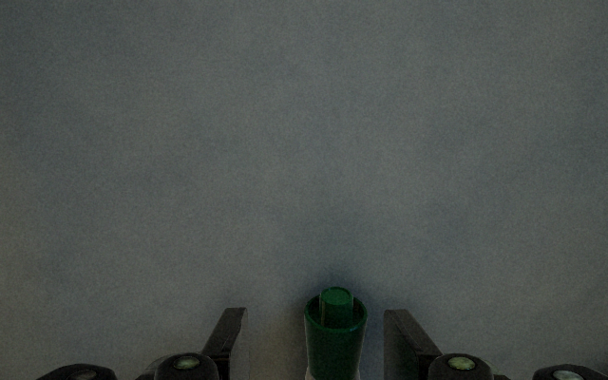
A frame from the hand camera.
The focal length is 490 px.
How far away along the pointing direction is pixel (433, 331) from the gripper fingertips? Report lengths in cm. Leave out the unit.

1.6

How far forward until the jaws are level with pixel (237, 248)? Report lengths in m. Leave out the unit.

0.007

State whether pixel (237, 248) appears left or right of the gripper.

left

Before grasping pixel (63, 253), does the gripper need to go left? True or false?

true

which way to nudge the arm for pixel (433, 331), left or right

right

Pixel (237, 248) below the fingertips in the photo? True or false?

false

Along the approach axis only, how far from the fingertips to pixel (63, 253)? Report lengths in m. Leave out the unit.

0.008

